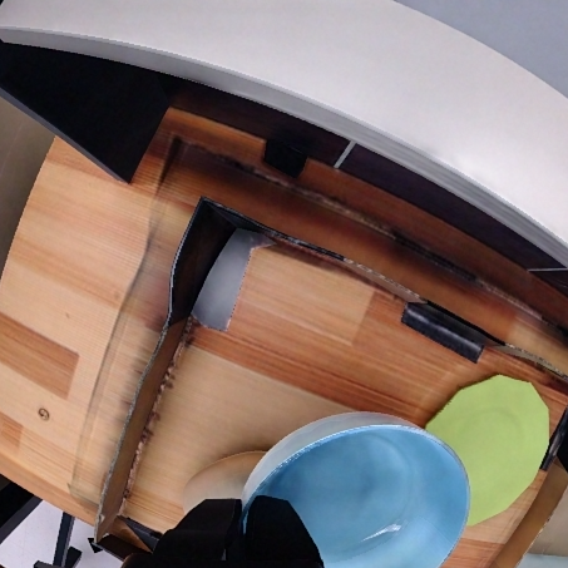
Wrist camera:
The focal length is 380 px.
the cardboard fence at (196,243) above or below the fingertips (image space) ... above
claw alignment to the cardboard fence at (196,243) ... left 0.025 metres / up 0.091 metres
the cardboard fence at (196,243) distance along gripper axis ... 0.062 metres
